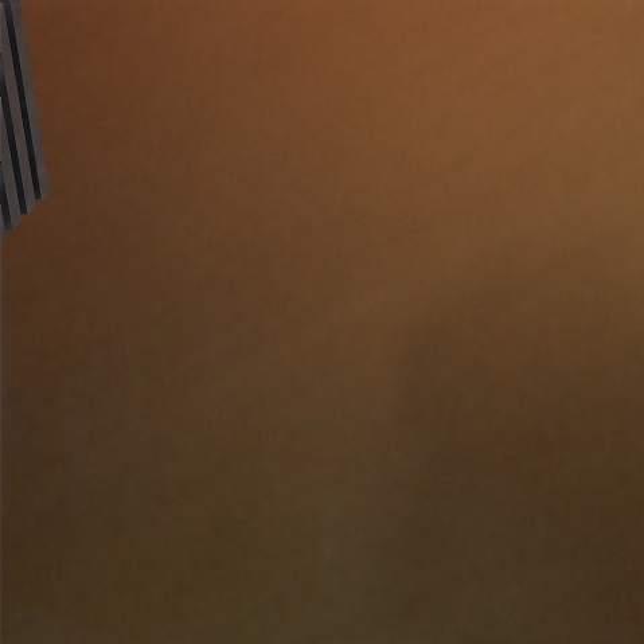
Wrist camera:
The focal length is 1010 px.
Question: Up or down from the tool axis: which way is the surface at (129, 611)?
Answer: down

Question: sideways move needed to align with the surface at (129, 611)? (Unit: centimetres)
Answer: left by 7.9

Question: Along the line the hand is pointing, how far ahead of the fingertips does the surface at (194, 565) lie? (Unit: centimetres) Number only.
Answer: 8.2

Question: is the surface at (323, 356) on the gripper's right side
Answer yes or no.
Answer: No

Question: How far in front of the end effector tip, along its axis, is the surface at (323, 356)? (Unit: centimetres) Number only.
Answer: 11.3

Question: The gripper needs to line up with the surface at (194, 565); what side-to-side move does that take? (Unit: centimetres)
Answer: left by 6.2

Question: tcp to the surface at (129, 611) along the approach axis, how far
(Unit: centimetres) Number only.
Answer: 7.5

